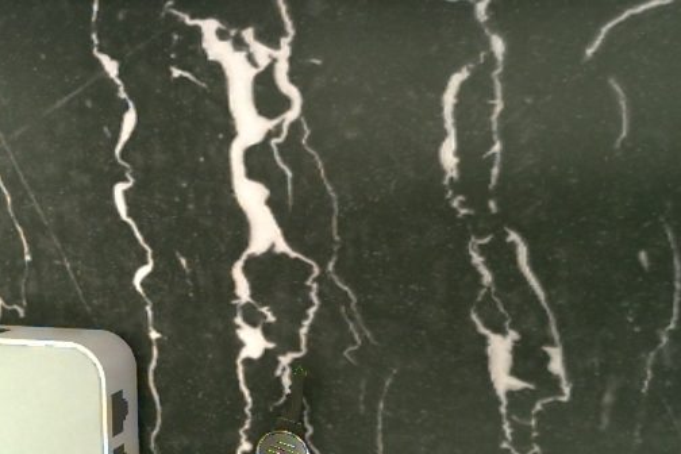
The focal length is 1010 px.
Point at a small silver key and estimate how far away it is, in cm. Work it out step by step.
Location: (279, 449)
Endpoints: (259, 442), (309, 449)
Size in the image = √((309 − 259)² + (449 − 442)²) = 50 px
Actual size ≈ 1.4 cm
Depth = focal length × actual size ÷ size in the image = 1010 × 1.4 ÷ 50 = 28.3 cm
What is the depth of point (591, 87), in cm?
23.5
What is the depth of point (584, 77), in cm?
23.5
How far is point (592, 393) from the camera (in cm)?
24.5
